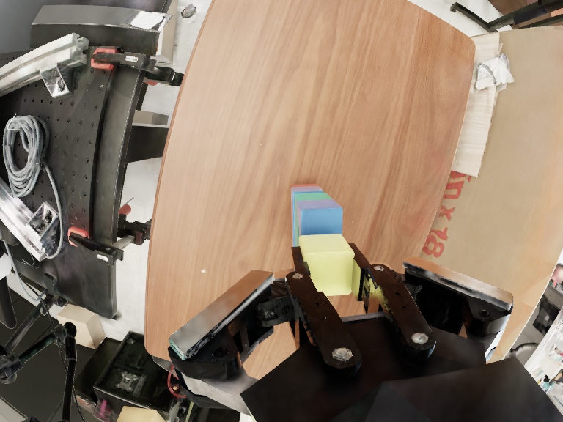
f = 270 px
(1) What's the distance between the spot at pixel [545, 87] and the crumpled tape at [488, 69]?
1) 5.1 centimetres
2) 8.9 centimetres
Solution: 2
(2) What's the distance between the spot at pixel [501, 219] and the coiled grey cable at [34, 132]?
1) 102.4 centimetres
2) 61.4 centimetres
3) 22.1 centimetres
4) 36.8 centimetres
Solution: 2
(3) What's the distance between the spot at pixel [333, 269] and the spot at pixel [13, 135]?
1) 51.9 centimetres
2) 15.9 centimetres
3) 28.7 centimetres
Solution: 1
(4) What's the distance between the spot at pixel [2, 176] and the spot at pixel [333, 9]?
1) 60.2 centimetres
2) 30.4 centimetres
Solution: 1
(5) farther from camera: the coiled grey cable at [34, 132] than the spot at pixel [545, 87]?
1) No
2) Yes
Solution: 2
